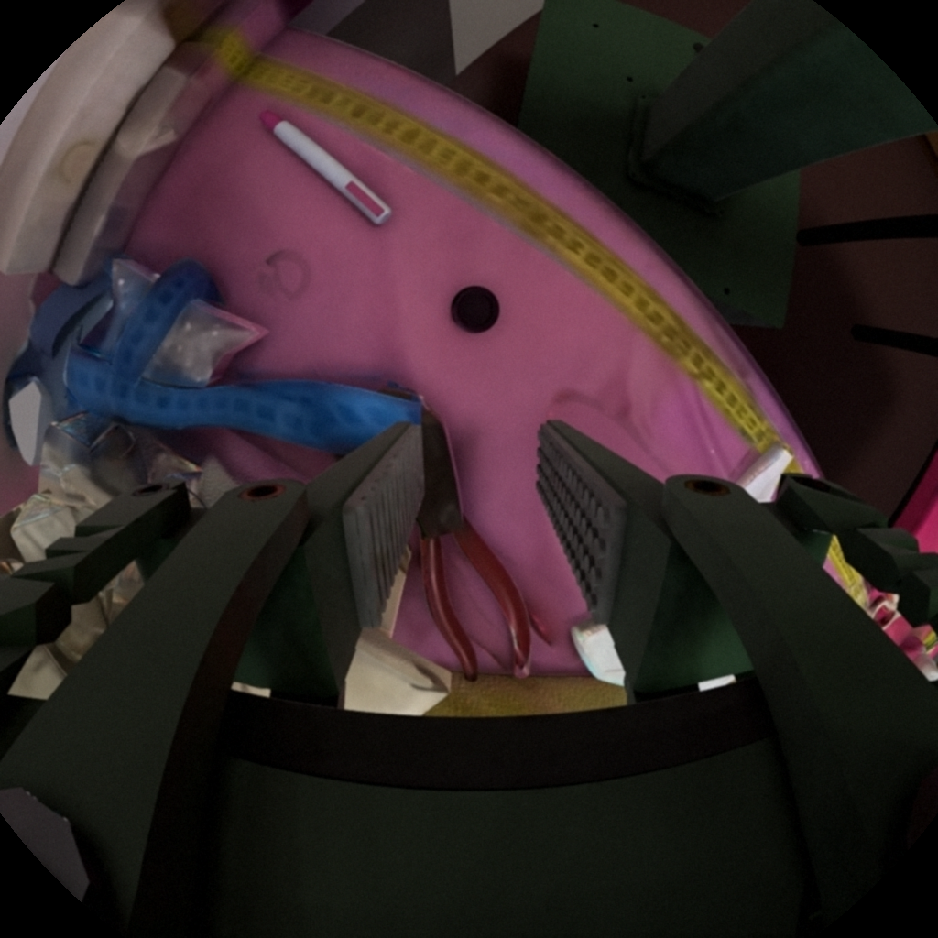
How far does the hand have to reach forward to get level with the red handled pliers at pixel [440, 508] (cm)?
6 centimetres.
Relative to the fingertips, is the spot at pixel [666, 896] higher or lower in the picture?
In the picture, the spot at pixel [666, 896] appears lower than the fingertips.
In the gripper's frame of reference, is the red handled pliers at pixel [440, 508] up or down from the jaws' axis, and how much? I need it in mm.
The up/down move of the end effector in its own frame that lines it up with the red handled pliers at pixel [440, 508] is 39 millimetres down.
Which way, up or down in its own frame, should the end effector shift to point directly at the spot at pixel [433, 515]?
In the tool frame, pointing straight at the spot at pixel [433, 515] requires the gripper to move down.
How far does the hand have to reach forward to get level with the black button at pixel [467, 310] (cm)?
6 centimetres.
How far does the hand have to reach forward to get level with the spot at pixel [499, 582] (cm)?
6 centimetres.
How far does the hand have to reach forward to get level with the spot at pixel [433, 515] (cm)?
6 centimetres.
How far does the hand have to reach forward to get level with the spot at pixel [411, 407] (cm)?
5 centimetres.
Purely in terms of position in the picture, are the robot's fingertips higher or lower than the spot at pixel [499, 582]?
The robot's fingertips are higher in the picture.
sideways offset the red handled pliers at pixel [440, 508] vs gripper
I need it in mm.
For the red handled pliers at pixel [440, 508]: 17 millimetres left.
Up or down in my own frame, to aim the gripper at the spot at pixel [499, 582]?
In the gripper's own frame, pointing straight at the spot at pixel [499, 582] requires the gripper to move down.
